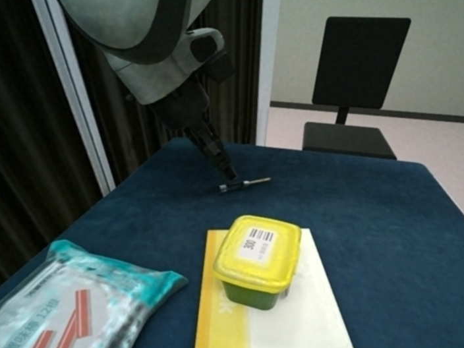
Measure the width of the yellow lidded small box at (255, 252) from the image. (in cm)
Looks like 7.7 cm.
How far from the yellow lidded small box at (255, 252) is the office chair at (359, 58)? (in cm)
I get 153.2 cm.
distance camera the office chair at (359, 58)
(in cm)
I'd estimate 137.1 cm.
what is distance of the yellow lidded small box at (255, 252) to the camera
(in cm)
The depth is 25.7 cm.
